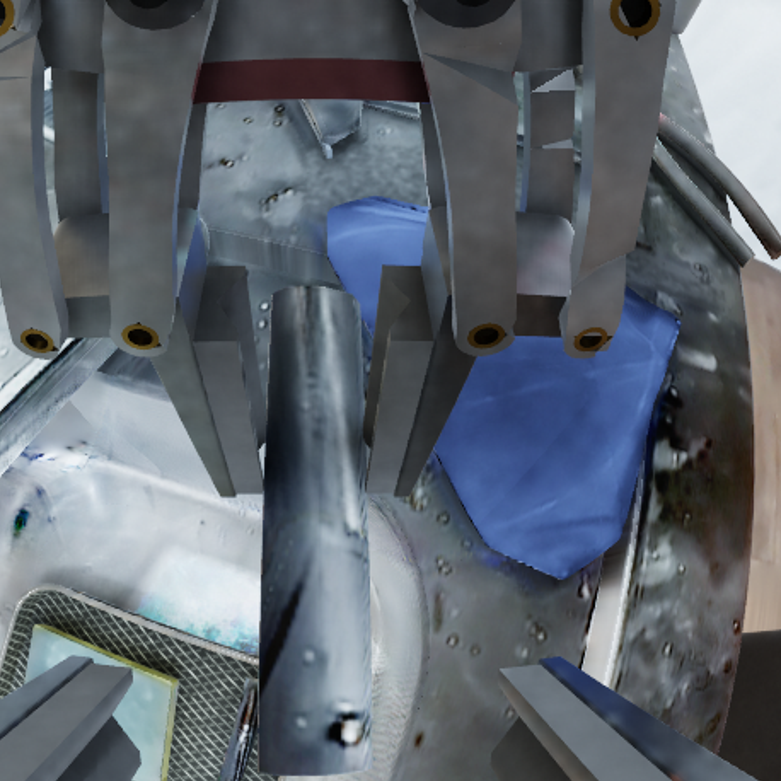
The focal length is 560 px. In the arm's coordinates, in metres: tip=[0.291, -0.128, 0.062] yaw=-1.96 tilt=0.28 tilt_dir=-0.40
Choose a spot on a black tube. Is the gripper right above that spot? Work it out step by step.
Black tube: pixel (299, 544)
Going straight down, the gripper lands at: (316, 690)
Error right in the picture ~ -0.005 m
Error up in the picture ~ 0.035 m
Picture right, in the arm's axes = (cos(yaw), sin(yaw)) = (cos(-1.96), sin(-1.96)) = (-0.379, -0.925)
Picture up, in the arm's axes = (-sin(yaw), cos(yaw)) = (0.925, -0.379)
Move = error right * picture right + error up * picture up = -0.005 * (-0.379, -0.925) + 0.035 * (0.925, -0.379) = (0.034, -0.009) m
New position = tip + move = (0.291, -0.128) + (0.034, -0.009) = (0.325, -0.137) m
Length of the move = sqrt(0.034**2 + (-0.009)**2) = 0.035 m
Lined up (within 0.02 m)? 0.035 >= 0.02, so no
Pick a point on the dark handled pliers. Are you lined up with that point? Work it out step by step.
Dark handled pliers: pixel (672, 130)
Going straight down, the gripper lands at: (316, 690)
Error right in the picture ~ 0.233 m
Error up in the picture ~ 0.292 m
Picture right, in the arm's axes = (cos(yaw), sin(yaw)) = (cos(-1.96), sin(-1.96)) = (-0.379, -0.925)
Picture up, in the arm's axes = (-sin(yaw), cos(yaw)) = (0.925, -0.379)
Move = error right * picture right + error up * picture up = 0.233 * (-0.379, -0.925) + 0.292 * (0.925, -0.379) = (0.182, -0.326) m
New position = tip + move = (0.291, -0.128) + (0.182, -0.326) = (0.473, -0.454) m
Length of the move = sqrt(0.182**2 + (-0.326)**2) = 0.373 m
Lined up (within 0.02 m)? 0.373 >= 0.02, so no
